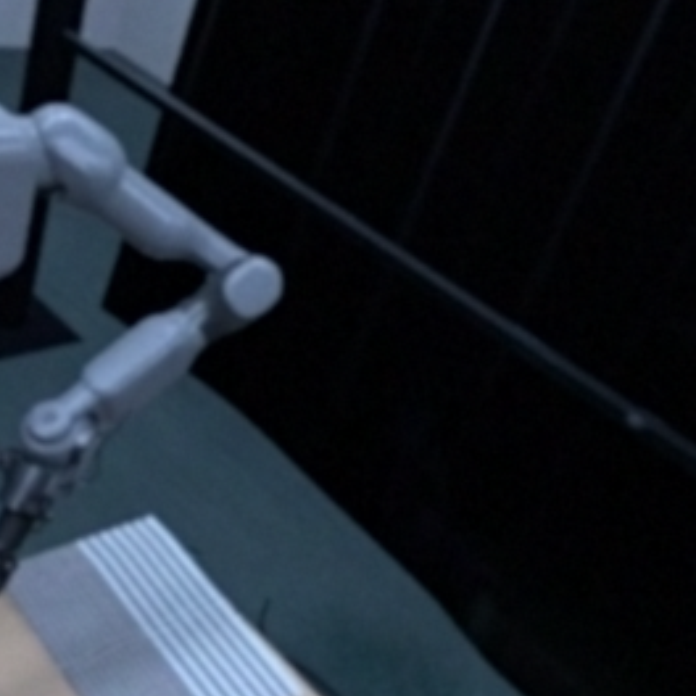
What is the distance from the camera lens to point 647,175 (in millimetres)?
2301

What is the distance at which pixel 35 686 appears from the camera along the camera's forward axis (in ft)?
5.164

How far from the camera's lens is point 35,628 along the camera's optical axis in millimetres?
1653

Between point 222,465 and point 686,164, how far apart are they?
5.310ft

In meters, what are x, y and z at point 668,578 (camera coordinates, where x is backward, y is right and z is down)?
(-2.371, 0.740, 0.525)

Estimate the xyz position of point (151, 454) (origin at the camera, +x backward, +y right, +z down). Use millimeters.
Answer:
(-3061, -565, 301)

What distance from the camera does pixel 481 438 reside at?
269.0cm

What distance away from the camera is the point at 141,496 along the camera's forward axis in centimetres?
290.0

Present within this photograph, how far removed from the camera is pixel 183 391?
3364mm

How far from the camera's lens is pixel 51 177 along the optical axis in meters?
1.445

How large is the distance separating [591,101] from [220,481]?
4.951 ft

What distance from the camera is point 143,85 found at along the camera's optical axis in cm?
266.8

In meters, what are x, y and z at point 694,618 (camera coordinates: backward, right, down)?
(-2.336, 0.788, 0.606)

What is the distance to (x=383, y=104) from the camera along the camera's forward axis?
280.4cm

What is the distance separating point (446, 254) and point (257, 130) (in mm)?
770

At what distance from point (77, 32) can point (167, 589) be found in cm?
176.3
